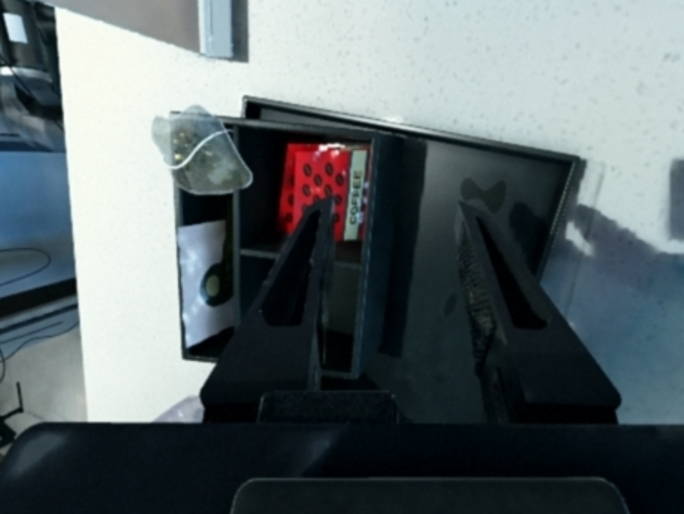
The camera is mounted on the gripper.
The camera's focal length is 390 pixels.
Operator question: is point (116,12) on the right of the gripper?
=> No
Which side would I find point (653,332) on relative to my fingers, left or right?
=> Right
If we only count the gripper's forward direction, how far is point (653,332) from the fingertips?
=> 5 centimetres
Robot self-check: advance 39 centimetres in gripper direction; still short of point (116,12)?
=> No
